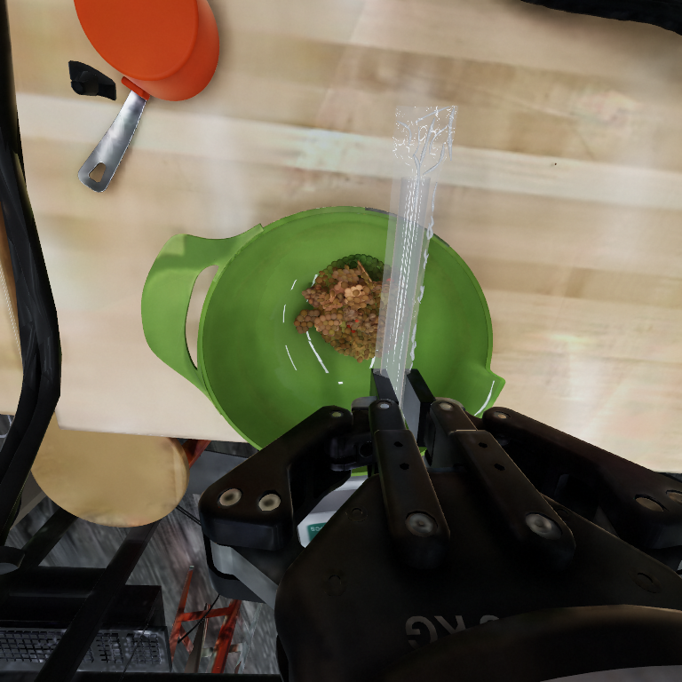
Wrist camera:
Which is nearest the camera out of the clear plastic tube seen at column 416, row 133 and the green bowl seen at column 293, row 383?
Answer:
clear plastic tube
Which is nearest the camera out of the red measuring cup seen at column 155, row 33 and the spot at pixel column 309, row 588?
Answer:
spot at pixel column 309, row 588
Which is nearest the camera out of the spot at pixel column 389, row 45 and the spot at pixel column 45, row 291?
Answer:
spot at pixel column 45, row 291
